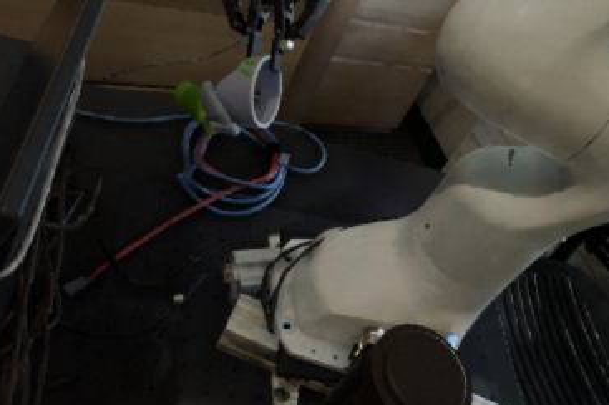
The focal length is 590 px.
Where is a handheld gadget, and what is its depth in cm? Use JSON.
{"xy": [234, 107], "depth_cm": 67.3}
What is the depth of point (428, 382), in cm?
17.5
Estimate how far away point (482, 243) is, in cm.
50.1
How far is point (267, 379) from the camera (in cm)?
59.9
